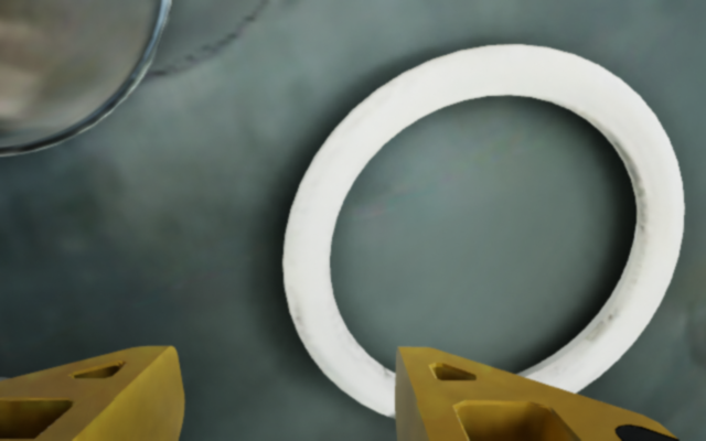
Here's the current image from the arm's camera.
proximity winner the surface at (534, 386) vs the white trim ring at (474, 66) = surface at (534, 386)
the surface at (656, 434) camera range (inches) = 2.5
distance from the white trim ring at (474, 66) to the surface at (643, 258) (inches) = 2.4
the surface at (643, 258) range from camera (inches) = 5.4
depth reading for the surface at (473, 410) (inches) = 2.8
